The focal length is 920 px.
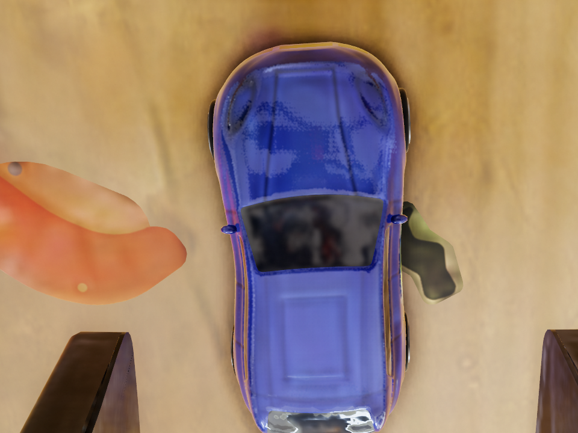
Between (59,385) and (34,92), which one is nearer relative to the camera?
(59,385)

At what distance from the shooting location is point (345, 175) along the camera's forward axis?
0.147m

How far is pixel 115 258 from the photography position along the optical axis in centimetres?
17.3

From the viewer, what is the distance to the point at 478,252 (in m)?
0.172

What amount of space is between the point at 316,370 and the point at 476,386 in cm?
4.2

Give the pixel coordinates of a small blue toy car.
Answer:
(324, 171)

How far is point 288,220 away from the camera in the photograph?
0.148 metres

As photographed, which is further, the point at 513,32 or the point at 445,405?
the point at 445,405

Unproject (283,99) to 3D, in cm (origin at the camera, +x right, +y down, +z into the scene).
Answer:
(-0.1, -1.9, 14.6)

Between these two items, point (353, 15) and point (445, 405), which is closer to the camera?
point (353, 15)

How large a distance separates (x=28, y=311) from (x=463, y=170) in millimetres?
87

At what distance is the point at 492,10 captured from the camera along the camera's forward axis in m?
0.157

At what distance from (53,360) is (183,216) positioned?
0.040 meters

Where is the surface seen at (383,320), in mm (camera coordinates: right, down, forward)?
(16, 17, 153)

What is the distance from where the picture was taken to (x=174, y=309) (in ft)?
0.579

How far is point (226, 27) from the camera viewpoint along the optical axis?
6.24 inches

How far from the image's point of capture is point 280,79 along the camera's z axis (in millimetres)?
146

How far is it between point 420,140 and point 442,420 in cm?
5.8
